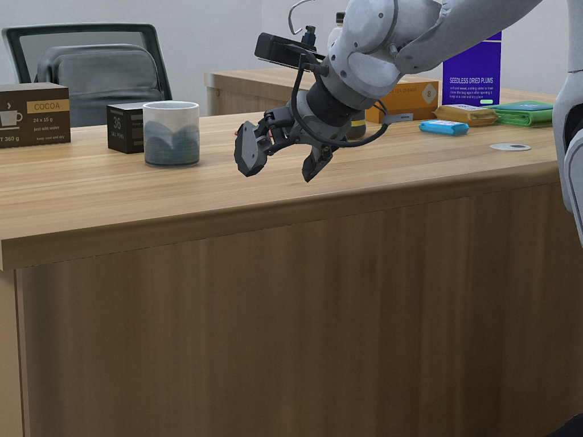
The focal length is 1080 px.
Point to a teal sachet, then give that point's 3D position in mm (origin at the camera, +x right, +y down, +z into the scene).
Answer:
(525, 108), at (471, -222, 2170)

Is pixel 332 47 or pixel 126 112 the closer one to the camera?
pixel 332 47

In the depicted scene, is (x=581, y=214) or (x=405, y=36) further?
(x=581, y=214)

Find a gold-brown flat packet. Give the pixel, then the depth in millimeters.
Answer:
(469,115), 2143 millimeters

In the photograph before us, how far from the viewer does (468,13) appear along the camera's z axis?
1076mm

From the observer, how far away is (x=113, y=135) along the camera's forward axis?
6.078 ft

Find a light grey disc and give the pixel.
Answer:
[514,146]

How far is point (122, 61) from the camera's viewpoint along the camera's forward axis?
9.217 feet

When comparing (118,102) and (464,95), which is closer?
(464,95)

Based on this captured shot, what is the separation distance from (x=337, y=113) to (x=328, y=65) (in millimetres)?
56

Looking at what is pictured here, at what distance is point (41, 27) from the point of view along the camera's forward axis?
9.436 feet

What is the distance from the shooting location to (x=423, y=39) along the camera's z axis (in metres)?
1.090

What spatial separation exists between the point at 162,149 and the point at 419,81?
731mm

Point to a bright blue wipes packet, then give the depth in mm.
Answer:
(448, 126), 2027 mm

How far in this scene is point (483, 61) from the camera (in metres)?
2.285

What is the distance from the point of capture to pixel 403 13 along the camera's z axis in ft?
3.601

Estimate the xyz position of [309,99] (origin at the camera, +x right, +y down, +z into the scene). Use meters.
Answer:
(0.020, -0.133, 1.204)

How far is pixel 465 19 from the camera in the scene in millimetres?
1080

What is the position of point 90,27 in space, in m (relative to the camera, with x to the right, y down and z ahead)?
(-0.550, -0.525, 2.951)

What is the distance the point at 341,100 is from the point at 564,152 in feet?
1.472

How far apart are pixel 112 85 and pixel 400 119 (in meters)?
1.717
